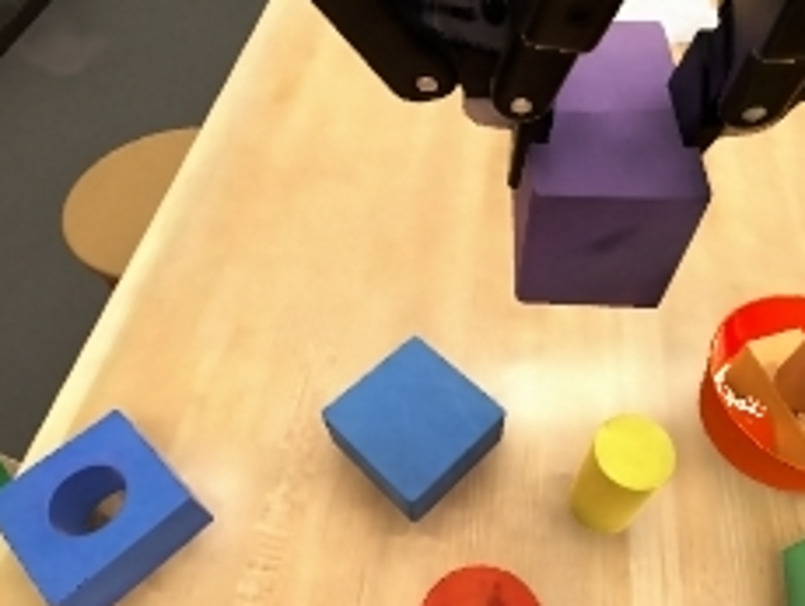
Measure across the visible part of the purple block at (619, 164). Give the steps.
Real span ~ 3.8 cm
Edges: (525, 164), (702, 164)
Apparent span = 702 - 525 = 177 px
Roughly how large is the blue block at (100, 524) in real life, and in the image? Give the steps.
Real span ~ 8.3 cm
Edges: (45, 457), (145, 577)
Apparent span = sqrt((145 - 45)**2 + (577 - 457)**2) = 156 px
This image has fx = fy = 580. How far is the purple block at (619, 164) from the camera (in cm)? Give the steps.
Distance = focal length * real span / apparent span = 580 * 3.8 / 177 = 12.5 cm
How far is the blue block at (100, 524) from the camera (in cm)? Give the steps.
Distance = focal length * real span / apparent span = 580 * 8.3 / 156 = 30.9 cm
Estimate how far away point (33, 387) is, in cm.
151.8
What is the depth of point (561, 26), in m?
0.09
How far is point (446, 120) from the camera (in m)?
0.52
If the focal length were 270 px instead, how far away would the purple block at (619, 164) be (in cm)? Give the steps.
Distance = focal length * real span / apparent span = 270 * 3.8 / 177 = 5.8 cm
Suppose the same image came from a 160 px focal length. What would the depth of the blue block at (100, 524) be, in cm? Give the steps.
Distance = focal length * real span / apparent span = 160 * 8.3 / 156 = 8.5 cm
